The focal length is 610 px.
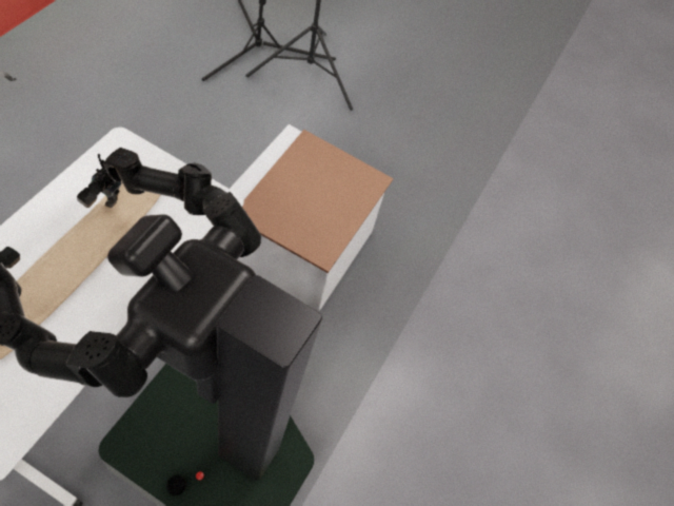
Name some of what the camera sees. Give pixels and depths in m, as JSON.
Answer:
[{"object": "brown board", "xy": [331, 199], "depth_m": 2.746}, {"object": "black tripod stand", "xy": [246, 50], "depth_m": 3.767}]

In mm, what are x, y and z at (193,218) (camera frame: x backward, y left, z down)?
(-2184, 517, -123)

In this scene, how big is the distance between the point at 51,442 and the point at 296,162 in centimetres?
157.2

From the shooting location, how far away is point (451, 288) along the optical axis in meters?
3.13

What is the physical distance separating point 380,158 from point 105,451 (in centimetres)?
213.8

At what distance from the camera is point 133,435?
2.20 m

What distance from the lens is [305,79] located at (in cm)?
376.2

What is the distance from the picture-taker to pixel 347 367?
2819 millimetres

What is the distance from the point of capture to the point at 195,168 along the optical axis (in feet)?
5.98

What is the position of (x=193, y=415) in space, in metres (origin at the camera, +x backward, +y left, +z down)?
(-2.270, 0.537, 0.608)

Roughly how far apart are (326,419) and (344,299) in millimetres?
601

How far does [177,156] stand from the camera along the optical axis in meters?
3.30

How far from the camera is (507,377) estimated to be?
2.92m

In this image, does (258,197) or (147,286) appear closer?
(147,286)

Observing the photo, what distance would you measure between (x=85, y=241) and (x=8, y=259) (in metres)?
0.32

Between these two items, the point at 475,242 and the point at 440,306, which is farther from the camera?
the point at 475,242

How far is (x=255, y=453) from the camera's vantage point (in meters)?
1.89

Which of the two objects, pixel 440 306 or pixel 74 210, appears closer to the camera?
pixel 74 210
